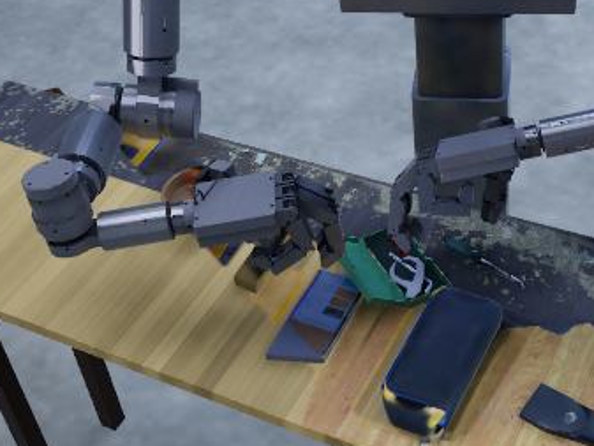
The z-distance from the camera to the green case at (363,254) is 1.64 meters.
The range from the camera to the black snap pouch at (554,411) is 1.40 meters.
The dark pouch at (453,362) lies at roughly 1.42 meters from the camera.
